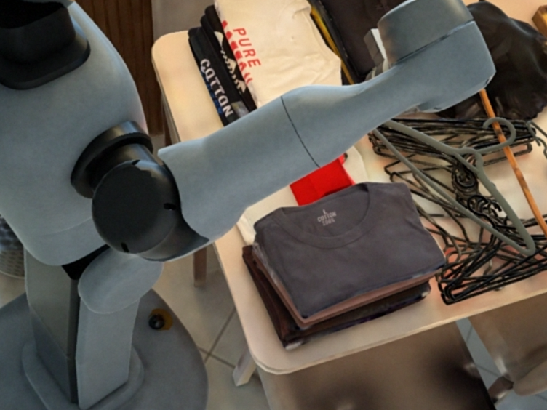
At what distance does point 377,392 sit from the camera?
1523 mm

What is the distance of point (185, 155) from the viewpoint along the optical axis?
741 millimetres

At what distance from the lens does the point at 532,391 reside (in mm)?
1572

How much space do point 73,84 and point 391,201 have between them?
26.25 inches

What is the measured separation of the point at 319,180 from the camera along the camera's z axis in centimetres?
132.1

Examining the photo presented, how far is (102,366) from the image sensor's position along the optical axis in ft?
4.68

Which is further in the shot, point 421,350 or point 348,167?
point 421,350

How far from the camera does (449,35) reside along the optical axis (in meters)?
0.68

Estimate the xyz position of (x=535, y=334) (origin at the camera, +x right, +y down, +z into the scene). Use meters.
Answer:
(0.618, 0.304, 1.638)

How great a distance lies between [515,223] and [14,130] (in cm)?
95.9

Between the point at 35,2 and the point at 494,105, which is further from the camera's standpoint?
the point at 494,105

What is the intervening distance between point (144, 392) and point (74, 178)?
101.6cm

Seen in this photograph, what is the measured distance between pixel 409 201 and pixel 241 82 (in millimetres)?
400

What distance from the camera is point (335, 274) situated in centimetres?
117.7

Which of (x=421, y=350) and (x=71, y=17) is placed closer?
(x=71, y=17)

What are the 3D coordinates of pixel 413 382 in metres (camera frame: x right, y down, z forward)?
(0.310, 0.392, 1.544)

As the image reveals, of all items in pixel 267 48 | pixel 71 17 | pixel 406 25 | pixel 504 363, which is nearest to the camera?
pixel 406 25

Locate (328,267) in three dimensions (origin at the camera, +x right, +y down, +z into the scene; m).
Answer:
(0.092, 0.104, 1.182)

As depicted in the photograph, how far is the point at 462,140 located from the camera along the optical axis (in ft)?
4.88

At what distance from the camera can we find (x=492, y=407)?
153.6 centimetres

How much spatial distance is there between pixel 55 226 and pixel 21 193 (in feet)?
0.38

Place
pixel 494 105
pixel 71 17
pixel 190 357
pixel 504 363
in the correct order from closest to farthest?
1. pixel 71 17
2. pixel 494 105
3. pixel 504 363
4. pixel 190 357

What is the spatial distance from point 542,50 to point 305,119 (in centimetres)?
108.7
